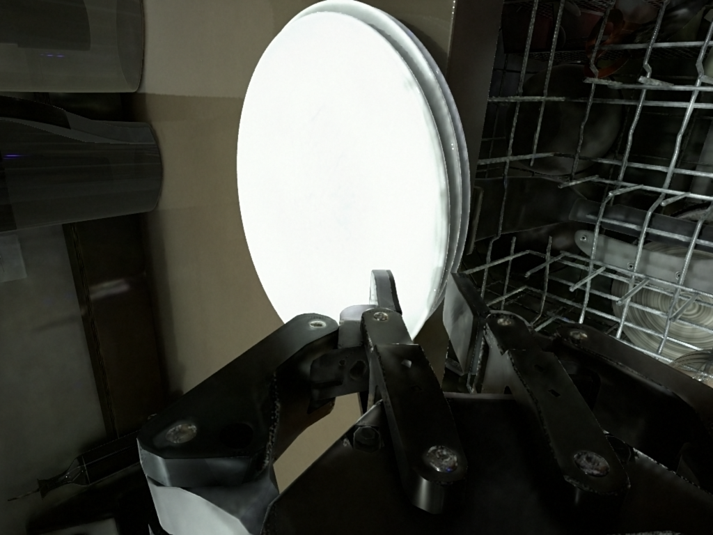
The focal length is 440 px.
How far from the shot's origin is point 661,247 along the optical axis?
59.9cm

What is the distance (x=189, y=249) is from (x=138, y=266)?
25.3 cm

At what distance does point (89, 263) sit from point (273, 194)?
1.774 feet

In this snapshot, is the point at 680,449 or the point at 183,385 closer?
the point at 680,449

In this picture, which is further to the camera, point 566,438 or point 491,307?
point 491,307

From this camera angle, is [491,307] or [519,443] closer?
[519,443]

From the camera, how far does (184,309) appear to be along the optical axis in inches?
25.06

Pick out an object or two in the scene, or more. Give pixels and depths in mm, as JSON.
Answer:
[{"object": "dark bottle", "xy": [90, 467], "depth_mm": 779}]

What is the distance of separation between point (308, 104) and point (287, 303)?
0.448ft

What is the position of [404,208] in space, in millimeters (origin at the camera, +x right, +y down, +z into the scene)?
(24, -29, 216)

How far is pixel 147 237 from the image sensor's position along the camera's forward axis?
0.71 metres

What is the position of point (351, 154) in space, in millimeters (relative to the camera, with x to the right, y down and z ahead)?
(-2, -62, 239)

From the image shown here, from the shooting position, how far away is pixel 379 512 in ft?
0.23

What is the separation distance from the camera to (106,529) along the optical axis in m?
0.80

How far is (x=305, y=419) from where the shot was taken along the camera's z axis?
0.12m

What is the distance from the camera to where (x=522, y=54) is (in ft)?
2.48

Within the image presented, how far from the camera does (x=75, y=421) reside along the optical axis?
31.34 inches

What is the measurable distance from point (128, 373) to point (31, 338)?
16.7 cm
